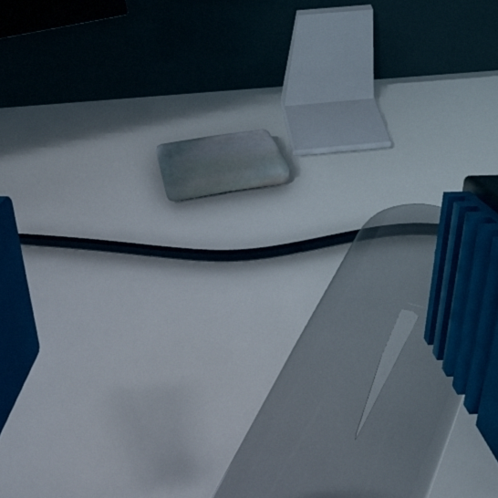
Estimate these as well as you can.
How long do you think the grey rounded slab is? In cm, please. No need to be exact. Format: JSON
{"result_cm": 6}

The grey rounded slab near (187, 171) is how far from the long black cable near (232, 257)? In cm, please. No need to be exact. Format: JSON
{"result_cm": 6}

